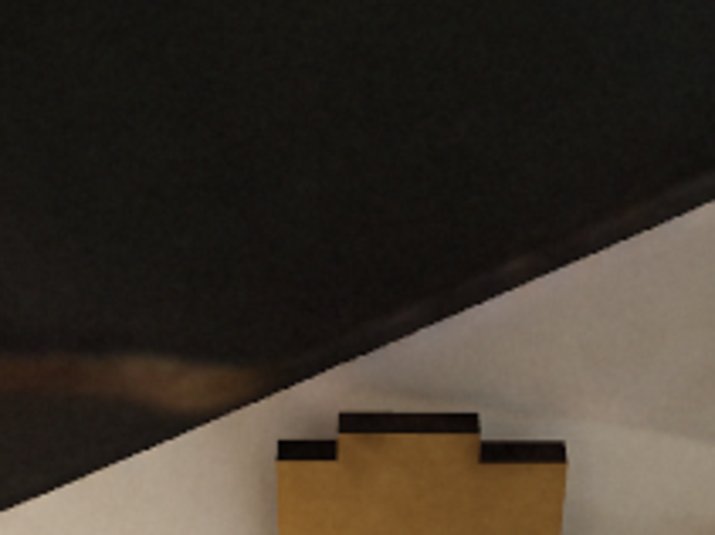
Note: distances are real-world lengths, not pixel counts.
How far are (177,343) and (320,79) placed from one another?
2.5cm

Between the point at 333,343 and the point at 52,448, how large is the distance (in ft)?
0.080

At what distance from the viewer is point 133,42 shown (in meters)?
0.103

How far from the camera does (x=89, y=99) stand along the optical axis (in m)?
0.106

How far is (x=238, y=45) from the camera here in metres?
0.103

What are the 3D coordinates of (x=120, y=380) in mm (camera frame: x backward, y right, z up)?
(-120, -18, -9)

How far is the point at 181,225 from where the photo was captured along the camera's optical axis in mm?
112

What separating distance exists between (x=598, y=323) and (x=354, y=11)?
29mm

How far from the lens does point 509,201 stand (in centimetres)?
11.0

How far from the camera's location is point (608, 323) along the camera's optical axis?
112 millimetres

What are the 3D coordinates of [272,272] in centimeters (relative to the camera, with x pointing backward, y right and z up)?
(-11.4, -0.6, 0.0)

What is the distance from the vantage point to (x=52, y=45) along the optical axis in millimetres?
104

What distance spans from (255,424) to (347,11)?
0.109 ft

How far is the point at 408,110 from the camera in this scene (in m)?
0.106

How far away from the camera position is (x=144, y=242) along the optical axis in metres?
0.112

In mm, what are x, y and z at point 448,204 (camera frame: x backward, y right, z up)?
(-110, 6, 4)
